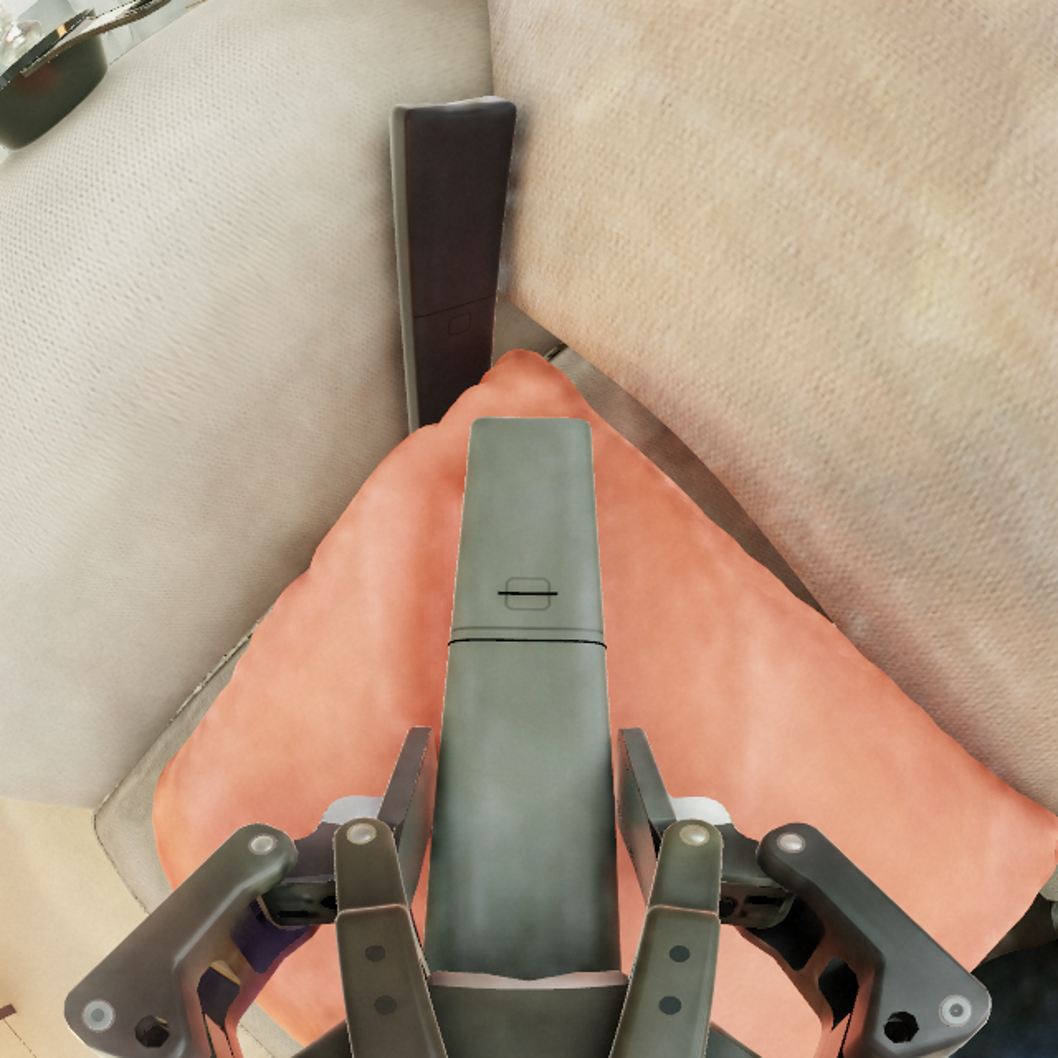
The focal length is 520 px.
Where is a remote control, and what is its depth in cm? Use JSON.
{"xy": [503, 893], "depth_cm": 9.6}
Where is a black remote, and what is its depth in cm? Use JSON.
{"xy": [467, 240], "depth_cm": 20.3}
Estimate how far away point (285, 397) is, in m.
0.23
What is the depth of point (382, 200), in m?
0.18
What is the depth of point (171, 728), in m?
0.30
